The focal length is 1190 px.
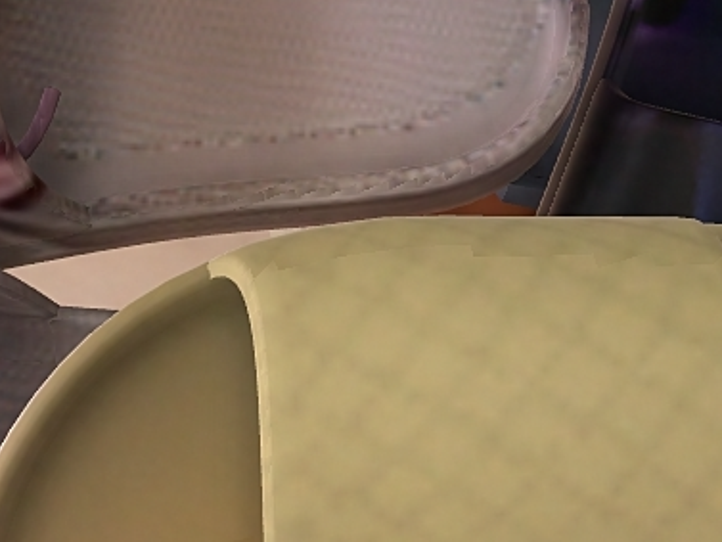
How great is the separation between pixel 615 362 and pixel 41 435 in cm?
8.9

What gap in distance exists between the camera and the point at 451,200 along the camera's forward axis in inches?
10.69

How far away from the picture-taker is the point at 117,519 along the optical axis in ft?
0.657

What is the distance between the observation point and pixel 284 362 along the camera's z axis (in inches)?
7.11

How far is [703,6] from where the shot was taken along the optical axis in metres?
0.299

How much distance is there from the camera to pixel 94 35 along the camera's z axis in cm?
27.5

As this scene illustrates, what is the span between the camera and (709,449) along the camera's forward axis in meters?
0.176

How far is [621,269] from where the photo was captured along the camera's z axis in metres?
0.187

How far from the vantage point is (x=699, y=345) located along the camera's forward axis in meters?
0.180

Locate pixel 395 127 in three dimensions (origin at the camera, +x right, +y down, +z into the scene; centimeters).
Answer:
(0.8, -3.3, 27.2)

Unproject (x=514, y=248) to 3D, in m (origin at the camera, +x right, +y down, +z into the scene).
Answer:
(0.025, -0.004, 0.190)

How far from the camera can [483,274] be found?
185 millimetres

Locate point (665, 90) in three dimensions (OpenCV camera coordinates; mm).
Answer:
(78, -46, 297)
